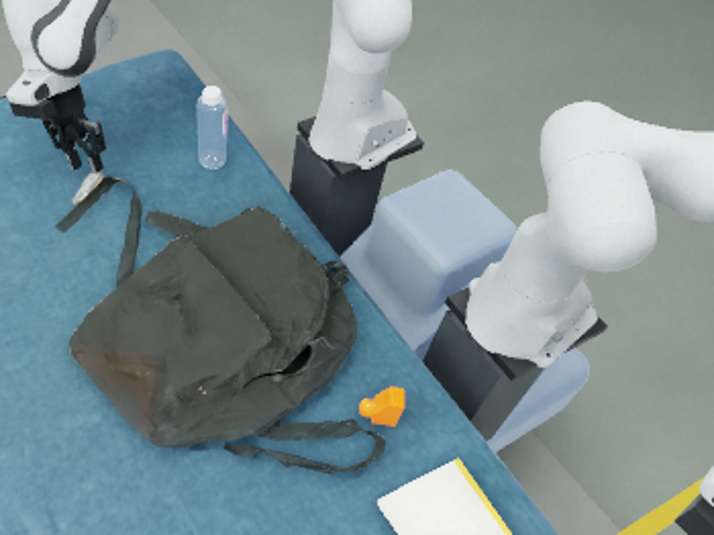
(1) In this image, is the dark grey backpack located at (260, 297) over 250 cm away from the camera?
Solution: No.
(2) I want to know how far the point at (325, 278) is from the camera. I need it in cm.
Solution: 114.0
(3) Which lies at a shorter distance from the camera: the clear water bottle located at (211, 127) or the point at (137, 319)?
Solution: point at (137, 319)
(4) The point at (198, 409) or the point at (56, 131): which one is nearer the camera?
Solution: point at (198, 409)
